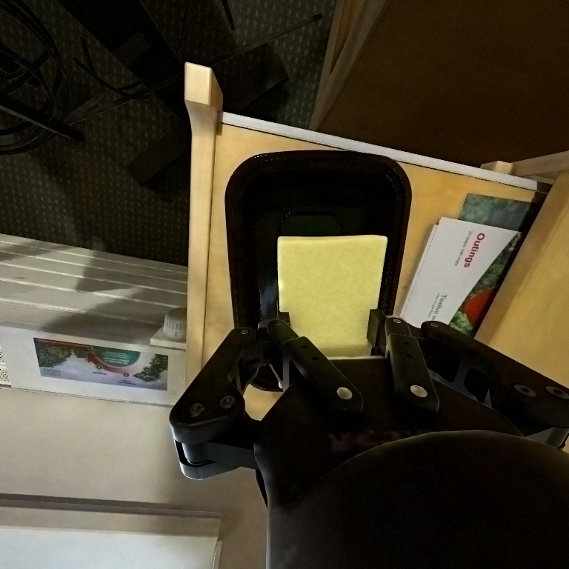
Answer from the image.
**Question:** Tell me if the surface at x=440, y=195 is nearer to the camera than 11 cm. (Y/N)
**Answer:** N

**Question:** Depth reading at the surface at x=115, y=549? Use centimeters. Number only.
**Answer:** 24.4

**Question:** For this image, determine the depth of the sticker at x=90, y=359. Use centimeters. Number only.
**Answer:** 35.1

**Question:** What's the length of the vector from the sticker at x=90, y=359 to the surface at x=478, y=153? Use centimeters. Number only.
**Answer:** 82.9

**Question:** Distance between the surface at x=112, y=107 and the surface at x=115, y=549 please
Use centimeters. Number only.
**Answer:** 59.4

